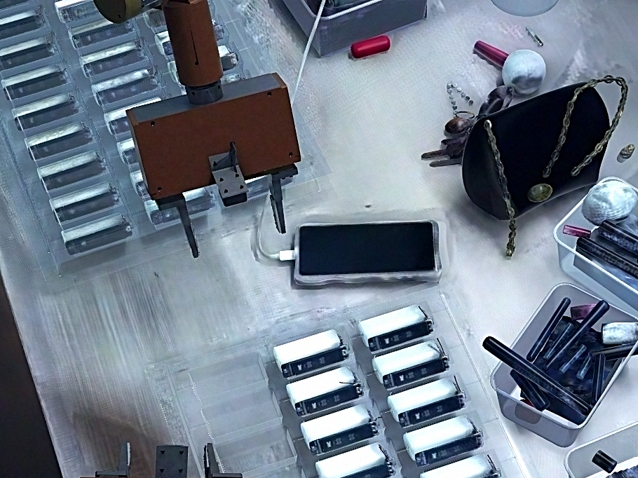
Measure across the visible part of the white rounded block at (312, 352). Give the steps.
Physical size ≈ 7.7 cm
Opposite edges: (279, 363), (348, 342)
Apparent size = √((348 - 279)² + (363 - 342)²) = 72 px
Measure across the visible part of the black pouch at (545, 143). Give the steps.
Physical size ≈ 21.8 cm
Opposite edges: (475, 205), (621, 77)
Apparent size = √((621 - 475)² + (205 - 77)²) = 194 px
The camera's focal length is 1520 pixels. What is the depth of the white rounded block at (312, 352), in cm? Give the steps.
Distance from the camera = focal length × physical size / apparent size = 1520 × 7.7 / 72 = 162.6 cm
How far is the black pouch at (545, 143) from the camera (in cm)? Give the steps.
Distance from the camera = focal length × physical size / apparent size = 1520 × 21.8 / 194 = 170.8 cm
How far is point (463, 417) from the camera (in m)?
1.558
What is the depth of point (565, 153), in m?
1.681
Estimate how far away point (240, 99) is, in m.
1.485
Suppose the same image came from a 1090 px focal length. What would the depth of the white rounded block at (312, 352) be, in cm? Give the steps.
Distance from the camera = focal length × physical size / apparent size = 1090 × 7.7 / 72 = 116.6 cm
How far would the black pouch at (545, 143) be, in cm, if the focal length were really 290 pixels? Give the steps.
Distance from the camera = focal length × physical size / apparent size = 290 × 21.8 / 194 = 32.6 cm
